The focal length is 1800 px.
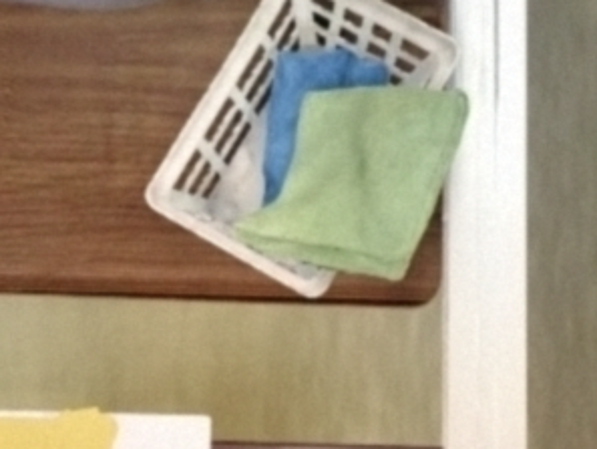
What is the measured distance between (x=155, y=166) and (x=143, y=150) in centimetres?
1.1

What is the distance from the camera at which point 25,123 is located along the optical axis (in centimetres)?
95.0

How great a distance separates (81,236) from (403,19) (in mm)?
202

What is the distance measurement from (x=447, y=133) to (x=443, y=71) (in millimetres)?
43

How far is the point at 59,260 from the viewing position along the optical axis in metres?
0.938

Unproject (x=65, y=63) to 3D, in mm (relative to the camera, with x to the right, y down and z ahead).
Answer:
(-124, -85, 955)

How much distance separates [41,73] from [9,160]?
49 mm

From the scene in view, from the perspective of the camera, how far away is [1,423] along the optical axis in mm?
823

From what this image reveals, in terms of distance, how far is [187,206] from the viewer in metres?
0.909

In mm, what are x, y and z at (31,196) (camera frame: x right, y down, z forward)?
(-140, -15, 944)

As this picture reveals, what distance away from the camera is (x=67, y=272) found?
0.937 m

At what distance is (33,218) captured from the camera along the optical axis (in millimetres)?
942

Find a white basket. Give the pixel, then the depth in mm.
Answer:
(230, 204), 939 mm

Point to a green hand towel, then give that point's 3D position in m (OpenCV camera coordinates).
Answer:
(372,178), at (0.036, -0.022, 0.866)

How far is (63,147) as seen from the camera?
0.948 meters

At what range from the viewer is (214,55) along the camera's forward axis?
37.58 inches
